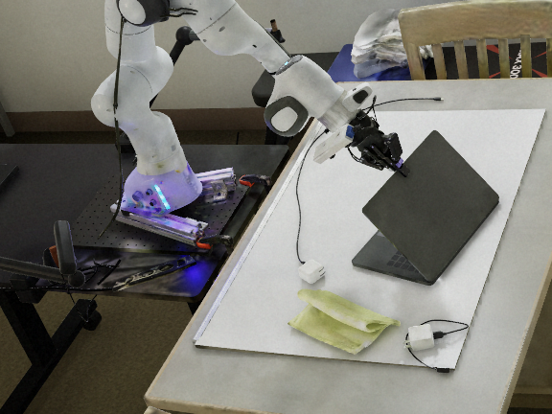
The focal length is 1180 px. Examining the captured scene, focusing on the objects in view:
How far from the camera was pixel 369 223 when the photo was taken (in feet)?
9.057

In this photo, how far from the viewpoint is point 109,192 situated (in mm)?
3217

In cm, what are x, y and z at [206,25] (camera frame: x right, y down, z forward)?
(-14.7, -38.4, 249.2)

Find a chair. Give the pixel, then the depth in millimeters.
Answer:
(470, 12), 3185 millimeters

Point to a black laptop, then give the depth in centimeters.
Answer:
[455, 192], 263.4 centimeters

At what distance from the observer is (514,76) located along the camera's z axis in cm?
372.8

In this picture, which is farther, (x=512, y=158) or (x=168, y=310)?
(x=168, y=310)

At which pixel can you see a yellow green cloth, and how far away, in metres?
(345, 316), 2.451 metres

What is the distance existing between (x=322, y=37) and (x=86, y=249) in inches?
62.93

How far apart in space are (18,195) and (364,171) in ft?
3.438

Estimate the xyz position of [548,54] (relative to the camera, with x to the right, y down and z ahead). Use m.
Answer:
(0.718, -0.403, 3.133)

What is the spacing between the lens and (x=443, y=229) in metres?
2.582

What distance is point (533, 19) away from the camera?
3115 millimetres

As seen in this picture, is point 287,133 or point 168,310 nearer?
point 287,133

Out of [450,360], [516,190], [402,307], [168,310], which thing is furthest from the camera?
[168,310]

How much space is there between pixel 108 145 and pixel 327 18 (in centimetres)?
115.7

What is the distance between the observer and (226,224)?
2953 millimetres

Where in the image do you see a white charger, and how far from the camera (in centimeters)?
(310,272), 262.9 centimeters

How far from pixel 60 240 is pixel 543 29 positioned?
55.68 inches

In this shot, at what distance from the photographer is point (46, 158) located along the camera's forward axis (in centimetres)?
348.7

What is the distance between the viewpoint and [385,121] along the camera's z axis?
308.3 cm
